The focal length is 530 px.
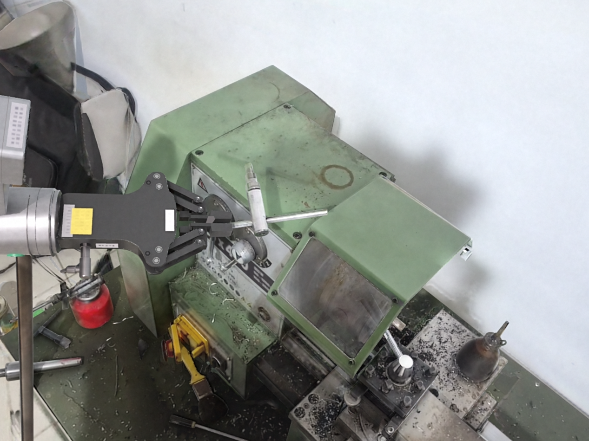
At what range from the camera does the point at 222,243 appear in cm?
72.5

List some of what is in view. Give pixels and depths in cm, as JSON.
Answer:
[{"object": "red oil can", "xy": [98, 311], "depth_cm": 89.0}, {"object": "green chuck guard", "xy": [389, 228], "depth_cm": 57.3}, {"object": "yellow paint brush", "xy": [208, 411], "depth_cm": 83.7}, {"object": "long brown rod", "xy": [24, 362], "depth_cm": 77.7}, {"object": "dark oil can", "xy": [469, 363], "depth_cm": 67.5}]

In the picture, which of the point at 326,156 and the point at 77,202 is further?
the point at 326,156

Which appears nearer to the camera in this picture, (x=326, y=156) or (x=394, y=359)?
(x=394, y=359)

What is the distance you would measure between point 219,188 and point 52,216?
251 millimetres

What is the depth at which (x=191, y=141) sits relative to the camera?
2.204ft

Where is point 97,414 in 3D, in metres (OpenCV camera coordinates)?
(-0.307, 0.303, 0.825)

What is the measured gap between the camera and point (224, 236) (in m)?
0.491

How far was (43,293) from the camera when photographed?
1839 mm

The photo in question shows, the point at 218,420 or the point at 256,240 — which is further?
the point at 218,420

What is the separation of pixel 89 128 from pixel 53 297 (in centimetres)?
88.1

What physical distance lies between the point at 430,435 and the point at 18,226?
47.7 centimetres

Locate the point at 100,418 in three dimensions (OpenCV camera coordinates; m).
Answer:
(-0.302, 0.309, 0.821)

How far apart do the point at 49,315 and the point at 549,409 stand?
88.5cm

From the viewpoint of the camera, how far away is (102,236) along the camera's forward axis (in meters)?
0.444

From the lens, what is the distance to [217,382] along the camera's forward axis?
0.879 metres

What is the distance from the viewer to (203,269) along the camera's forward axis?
2.723ft

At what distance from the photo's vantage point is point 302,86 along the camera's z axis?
0.777 meters
